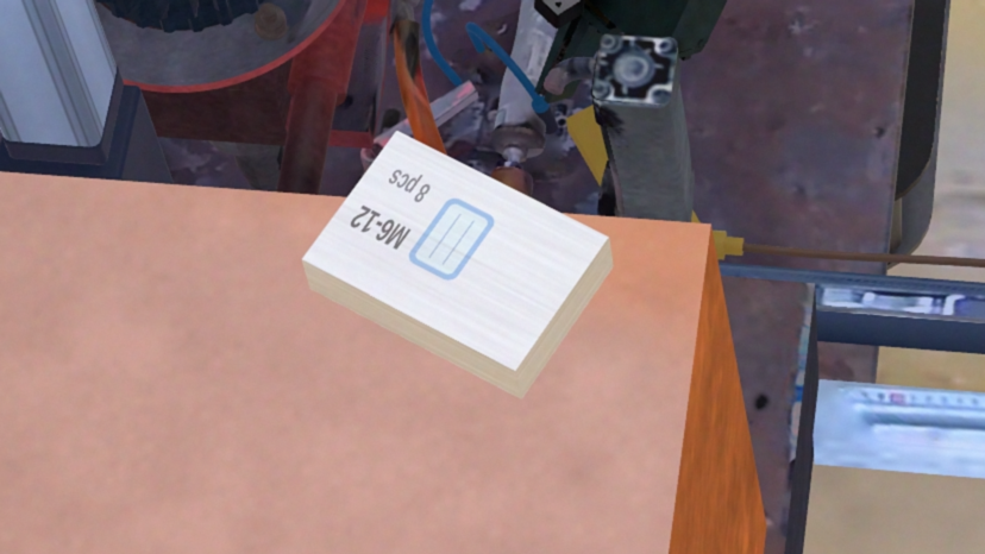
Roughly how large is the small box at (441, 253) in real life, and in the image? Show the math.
Actual size ≈ 13.2 cm
Opposite edges: (343, 202), (574, 323)
Size in the image = √((574 - 343)² + (323 - 202)²) = 261 px
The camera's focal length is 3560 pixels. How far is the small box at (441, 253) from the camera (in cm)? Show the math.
Depth = focal length × actual size / size in the image = 3560 × 13.2 / 261 = 180.0 cm
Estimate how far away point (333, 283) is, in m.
1.769
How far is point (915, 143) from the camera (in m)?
2.830
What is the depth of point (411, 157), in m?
1.792
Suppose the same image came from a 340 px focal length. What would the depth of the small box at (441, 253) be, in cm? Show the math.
Depth = focal length × actual size / size in the image = 340 × 13.2 / 261 = 17.2 cm
